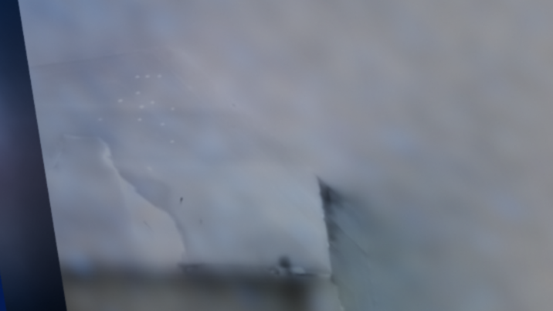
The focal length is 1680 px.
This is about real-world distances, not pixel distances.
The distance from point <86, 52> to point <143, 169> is 0.19 m.
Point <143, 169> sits 2.42 m from the camera.
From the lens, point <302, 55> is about 2.26 m away.
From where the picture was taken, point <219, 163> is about 2.37 m away.
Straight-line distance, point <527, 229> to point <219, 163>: 0.44 m.
